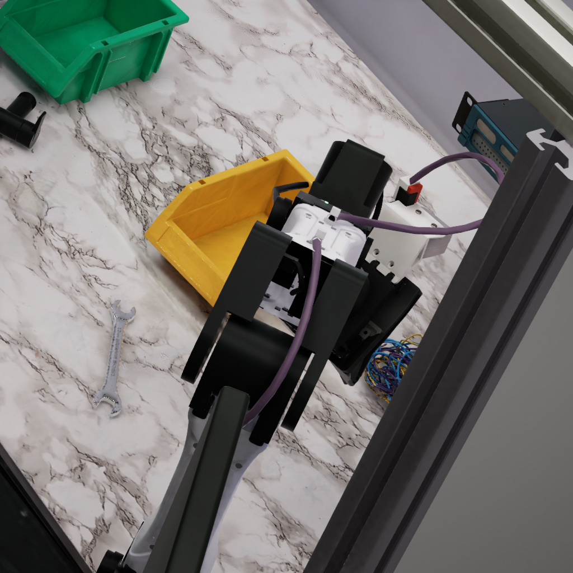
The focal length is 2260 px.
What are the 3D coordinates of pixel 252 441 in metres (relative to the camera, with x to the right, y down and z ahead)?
(-0.025, 0.112, 1.631)

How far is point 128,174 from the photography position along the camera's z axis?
2355mm

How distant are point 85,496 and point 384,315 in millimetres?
311

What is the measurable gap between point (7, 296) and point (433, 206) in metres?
0.537

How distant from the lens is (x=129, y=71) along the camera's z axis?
2.453 m

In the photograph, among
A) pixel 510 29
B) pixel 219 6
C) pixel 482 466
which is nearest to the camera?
pixel 510 29

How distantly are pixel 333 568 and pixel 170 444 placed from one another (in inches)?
39.24

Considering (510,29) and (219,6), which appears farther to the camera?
(219,6)

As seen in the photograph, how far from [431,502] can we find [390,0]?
5.208 feet

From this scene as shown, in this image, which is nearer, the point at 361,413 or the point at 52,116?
the point at 361,413

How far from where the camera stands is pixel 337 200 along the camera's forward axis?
189.3 centimetres

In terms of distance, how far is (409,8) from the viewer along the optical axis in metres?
2.577

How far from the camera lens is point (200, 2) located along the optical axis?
2.615 meters

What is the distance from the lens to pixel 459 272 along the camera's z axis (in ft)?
3.204

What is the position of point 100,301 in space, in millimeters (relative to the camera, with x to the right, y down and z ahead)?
(-181, 14, 2205)

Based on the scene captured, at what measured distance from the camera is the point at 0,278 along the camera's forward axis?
2184 mm

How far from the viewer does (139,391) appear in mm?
2133
